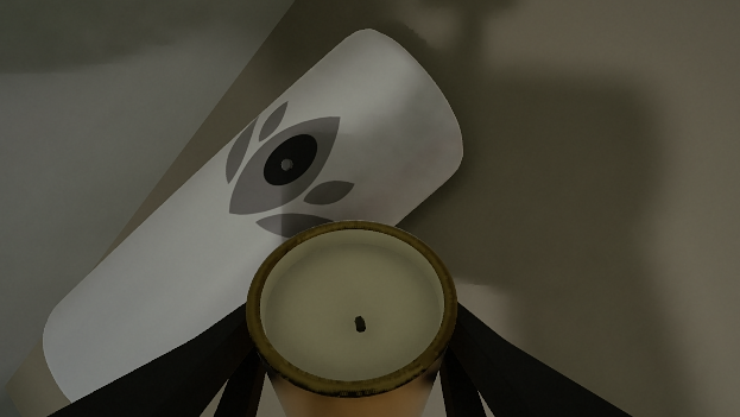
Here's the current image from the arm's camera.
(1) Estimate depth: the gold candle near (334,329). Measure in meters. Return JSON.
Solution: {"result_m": 0.094}
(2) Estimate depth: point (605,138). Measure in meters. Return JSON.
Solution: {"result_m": 0.159}
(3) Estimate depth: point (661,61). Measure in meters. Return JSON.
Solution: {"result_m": 0.154}
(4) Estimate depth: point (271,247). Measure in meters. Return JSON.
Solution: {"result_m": 0.140}
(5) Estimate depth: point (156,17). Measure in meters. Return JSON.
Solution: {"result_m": 0.154}
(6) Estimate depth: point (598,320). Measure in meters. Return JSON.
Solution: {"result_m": 0.157}
